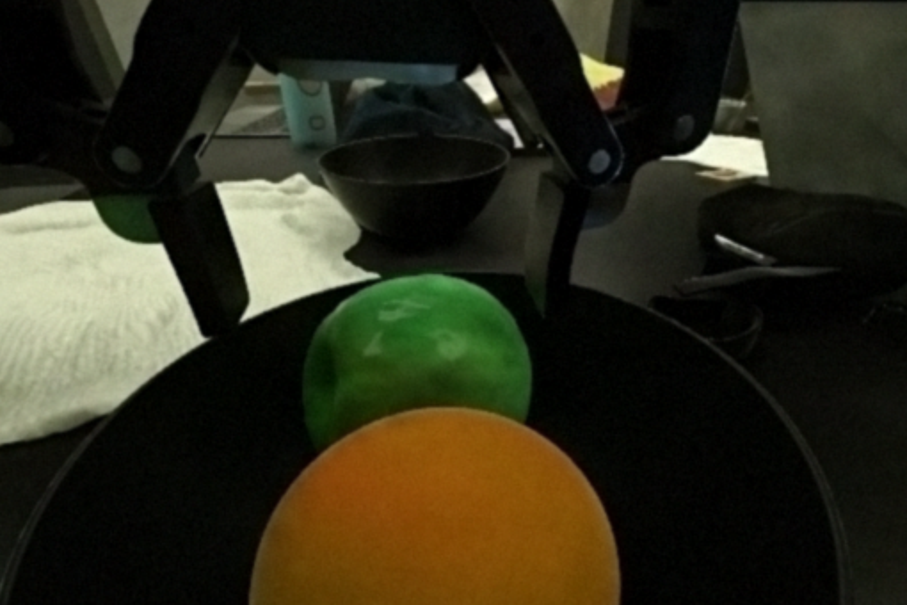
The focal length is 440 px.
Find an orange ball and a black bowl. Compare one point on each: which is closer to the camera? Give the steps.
Orange ball: pixel (399, 552), depth ≈ 6.5 cm
Black bowl: pixel (381, 198), depth ≈ 33.8 cm
Depths: 6.5 < 33.8
Answer: orange ball
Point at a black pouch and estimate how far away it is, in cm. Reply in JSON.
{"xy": [845, 235], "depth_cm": 28.7}
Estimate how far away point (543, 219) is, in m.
0.122
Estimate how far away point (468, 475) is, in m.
0.072
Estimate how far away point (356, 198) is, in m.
0.347
